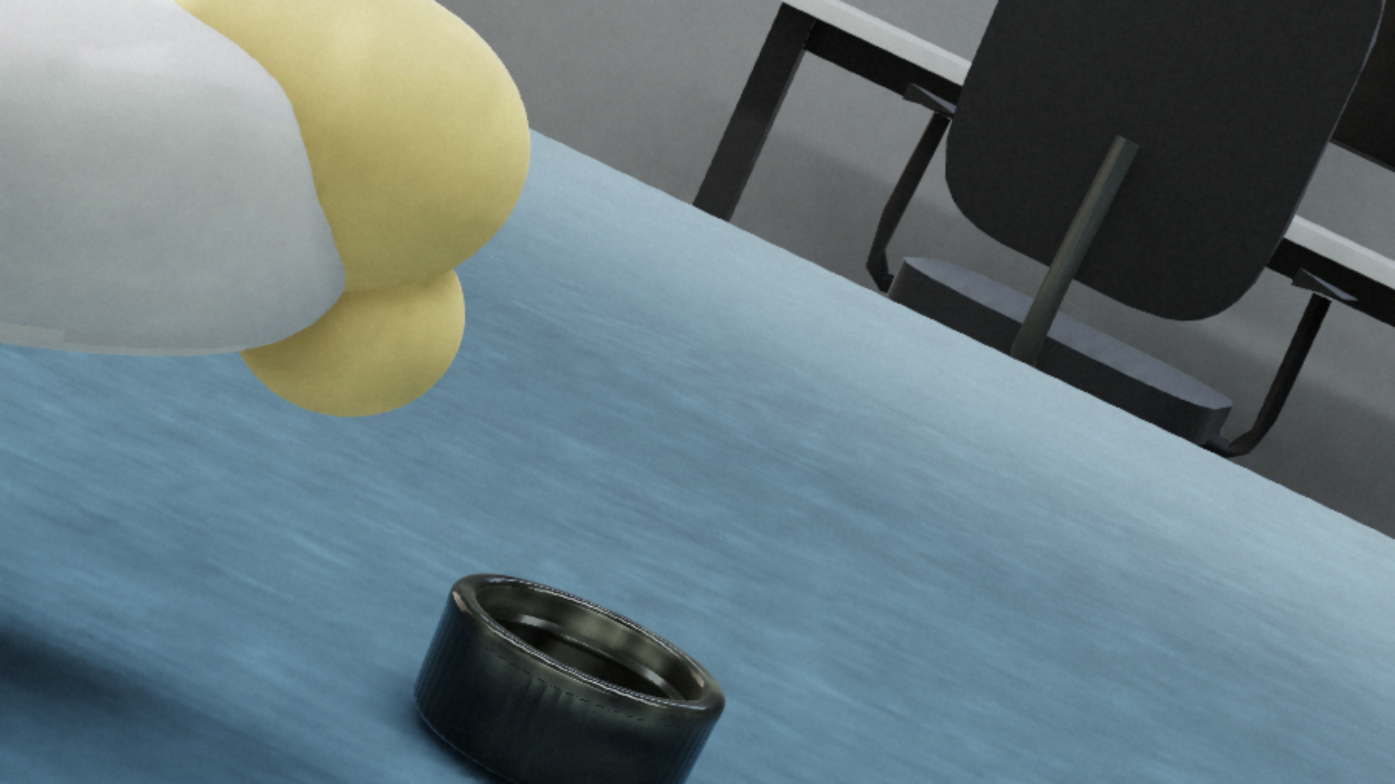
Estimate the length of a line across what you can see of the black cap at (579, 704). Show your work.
Physical size ~ 2.7 cm
Edges: (434, 632), (695, 762)
Apparent size = sqrt((695 - 434)**2 + (762 - 632)**2) = 292 px
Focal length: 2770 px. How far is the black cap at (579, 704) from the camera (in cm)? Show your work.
Distance from the camera = focal length * physical size / apparent size = 2770 * 2.7 / 292 = 25.6 cm
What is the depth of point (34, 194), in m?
0.20
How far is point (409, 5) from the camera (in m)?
0.21
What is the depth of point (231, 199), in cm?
20.5
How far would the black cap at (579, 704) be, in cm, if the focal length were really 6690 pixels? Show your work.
Distance from the camera = focal length * physical size / apparent size = 6690 * 2.7 / 292 = 61.9 cm
